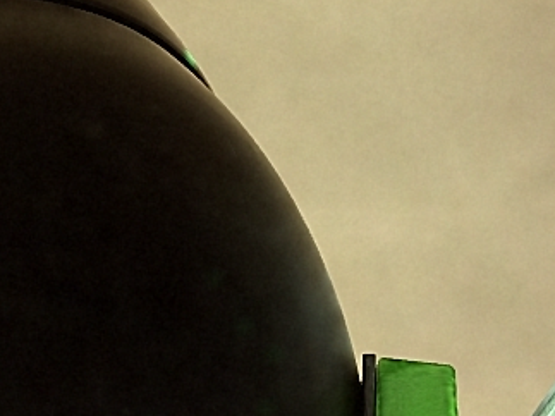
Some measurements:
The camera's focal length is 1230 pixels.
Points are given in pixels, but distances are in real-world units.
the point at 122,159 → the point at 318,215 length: 0.425 m
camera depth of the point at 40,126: 0.095 m
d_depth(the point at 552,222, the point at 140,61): 0.435 m
